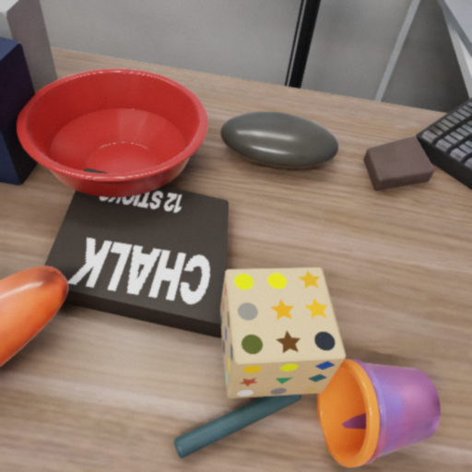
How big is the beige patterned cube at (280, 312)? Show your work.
Physical size ≈ 7.8 cm
Opposite edges: (278, 268), (286, 395)
Size in the image = √((286 - 278)² + (395 - 268)²) = 127 px
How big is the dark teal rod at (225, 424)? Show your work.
Physical size ≈ 7.4 cm
Opposite edges: (176, 449), (285, 395)
Size in the image = √((285 - 176)² + (449 - 395)²) = 122 px
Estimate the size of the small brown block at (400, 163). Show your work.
Physical size ≈ 6.5 cm
Opposite edges: (367, 173), (427, 156)
Size in the image = √((427 - 367)² + (173 - 156)²) = 62 px
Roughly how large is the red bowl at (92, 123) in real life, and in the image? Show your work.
Physical size ≈ 15.0 cm
Opposite edges: (17, 132), (206, 132)
Size in the image = 206 - 17 = 189 px
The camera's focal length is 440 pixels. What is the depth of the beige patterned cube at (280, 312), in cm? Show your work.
Depth = focal length × physical size / size in the image = 440 × 7.8 / 127 = 27.0 cm
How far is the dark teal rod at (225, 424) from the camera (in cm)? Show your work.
Depth = focal length × physical size / size in the image = 440 × 7.4 / 122 = 26.7 cm
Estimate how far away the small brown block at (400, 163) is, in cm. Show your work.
Depth = focal length × physical size / size in the image = 440 × 6.5 / 62 = 46.1 cm
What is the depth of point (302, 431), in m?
0.28
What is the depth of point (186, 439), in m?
0.26
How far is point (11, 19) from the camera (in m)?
0.36
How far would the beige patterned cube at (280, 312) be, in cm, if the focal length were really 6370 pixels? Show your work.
Depth = focal length × physical size / size in the image = 6370 × 7.8 / 127 = 391.2 cm
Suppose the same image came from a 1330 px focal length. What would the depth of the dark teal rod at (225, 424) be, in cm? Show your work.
Depth = focal length × physical size / size in the image = 1330 × 7.4 / 122 = 80.7 cm
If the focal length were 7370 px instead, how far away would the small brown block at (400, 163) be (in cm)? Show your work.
Depth = focal length × physical size / size in the image = 7370 × 6.5 / 62 = 772.7 cm
